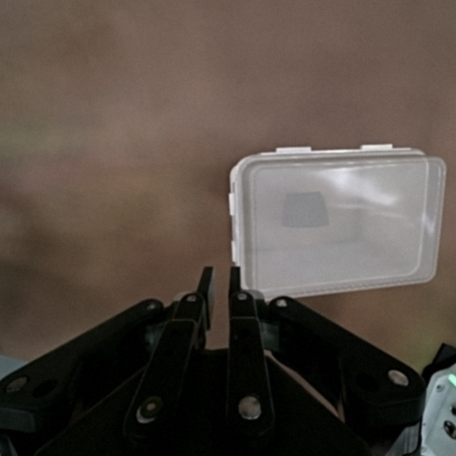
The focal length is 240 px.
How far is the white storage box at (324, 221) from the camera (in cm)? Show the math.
Physical size ≈ 21.6 cm
Opposite edges: (232, 226), (441, 215)
Size in pixels = sqrt((441 - 232)^2 + (226 - 215)^2) = 209 px
Distance = focal length * physical size / size in pixels = 240 * 21.6 / 209 = 24.8 cm
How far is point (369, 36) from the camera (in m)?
0.337
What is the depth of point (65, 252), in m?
0.324
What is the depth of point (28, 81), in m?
0.289
